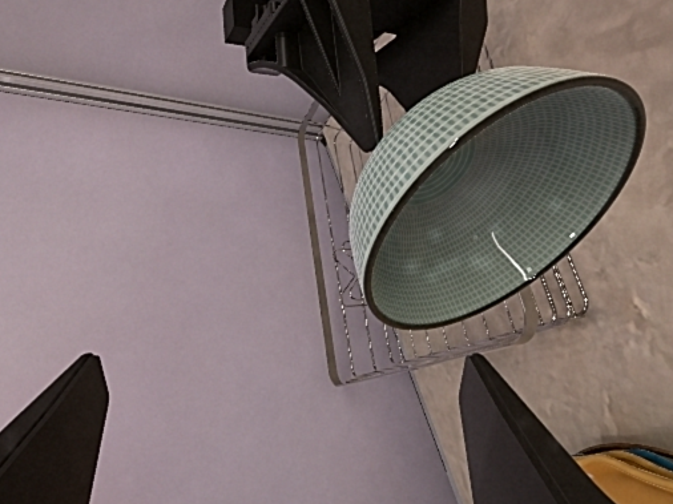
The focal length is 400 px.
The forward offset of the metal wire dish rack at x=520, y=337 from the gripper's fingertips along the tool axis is 15.3 cm.
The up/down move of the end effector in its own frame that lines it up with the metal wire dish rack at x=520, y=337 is 10.4 cm down.
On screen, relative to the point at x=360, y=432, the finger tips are higher.
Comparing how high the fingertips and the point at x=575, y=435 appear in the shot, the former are higher.
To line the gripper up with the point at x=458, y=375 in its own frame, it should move 17.5 cm right and 26.9 cm down.
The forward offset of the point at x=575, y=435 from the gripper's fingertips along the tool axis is 18.4 cm.
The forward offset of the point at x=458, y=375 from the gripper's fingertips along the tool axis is 30.2 cm.
